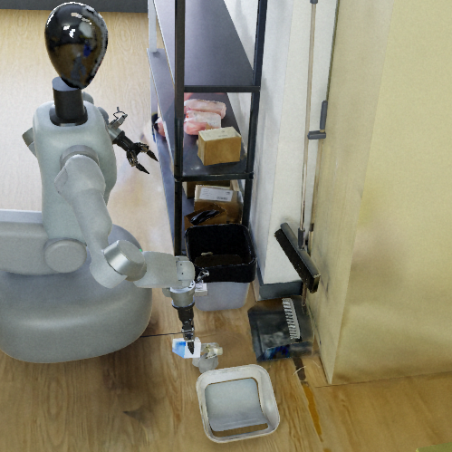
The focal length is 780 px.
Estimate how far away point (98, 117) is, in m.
2.346
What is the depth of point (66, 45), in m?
2.125
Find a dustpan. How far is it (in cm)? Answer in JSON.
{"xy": [283, 317], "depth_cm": 291.6}
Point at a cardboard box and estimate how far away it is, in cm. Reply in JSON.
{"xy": [225, 149], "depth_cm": 285.5}
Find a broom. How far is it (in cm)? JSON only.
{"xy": [310, 280], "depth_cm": 258.2}
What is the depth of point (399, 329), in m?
2.576
